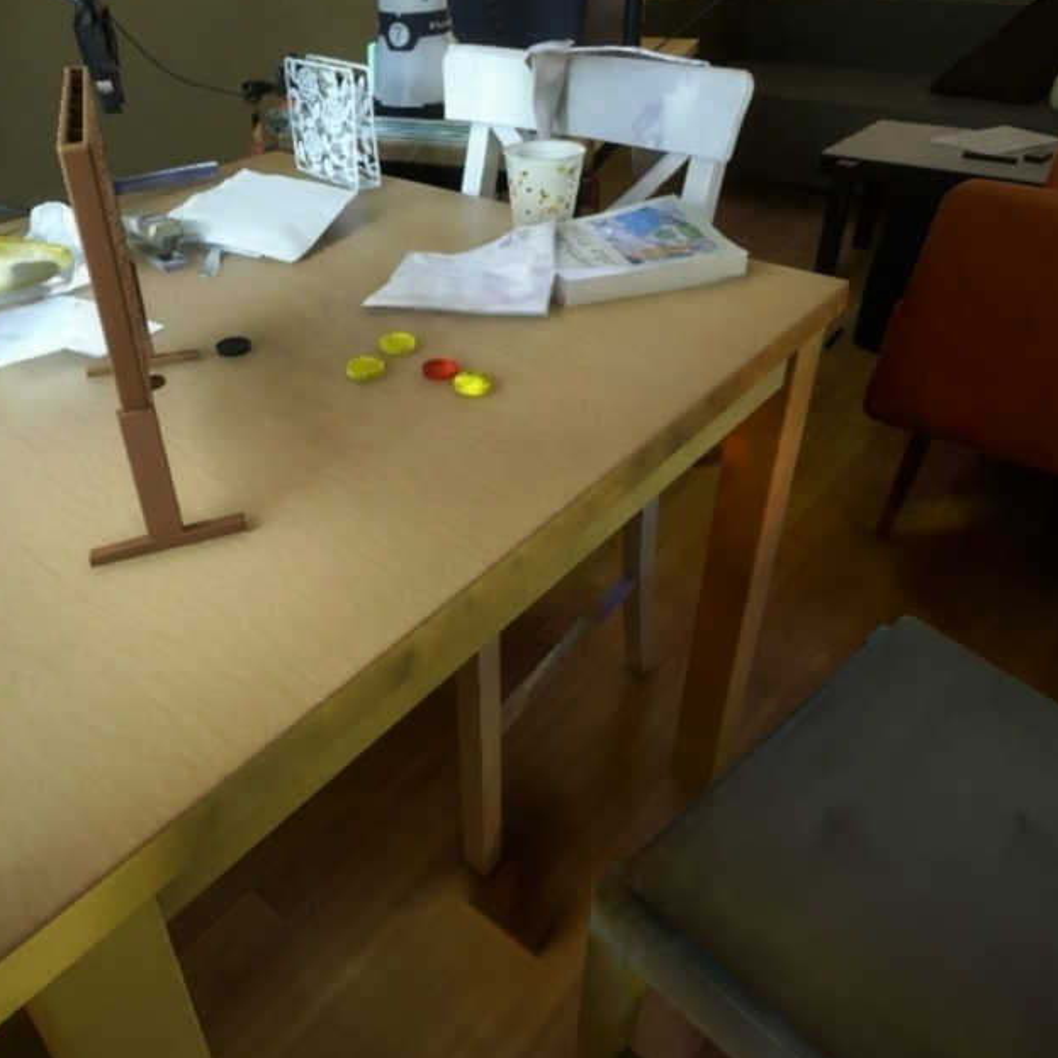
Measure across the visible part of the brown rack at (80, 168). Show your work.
Physical span ≈ 26.7 cm
Opposite edges: (62, 102), (169, 549)
Span in the image = √((169 - 62)² + (549 - 102)²) = 460 px
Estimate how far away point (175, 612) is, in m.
0.511
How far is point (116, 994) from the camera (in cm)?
43.0
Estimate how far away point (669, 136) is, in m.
1.041
